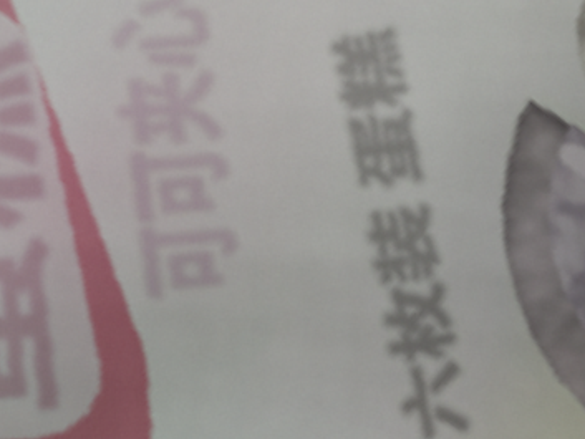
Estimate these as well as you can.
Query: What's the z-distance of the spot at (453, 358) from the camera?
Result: About 124 millimetres.
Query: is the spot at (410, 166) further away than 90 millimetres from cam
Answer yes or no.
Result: Yes.
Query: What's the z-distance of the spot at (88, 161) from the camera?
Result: About 124 millimetres.
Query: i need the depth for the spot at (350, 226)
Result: About 124 millimetres.
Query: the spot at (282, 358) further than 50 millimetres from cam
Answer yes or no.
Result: Yes.
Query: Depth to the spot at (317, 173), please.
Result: About 123 millimetres.
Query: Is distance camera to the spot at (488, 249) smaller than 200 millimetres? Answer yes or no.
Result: Yes.
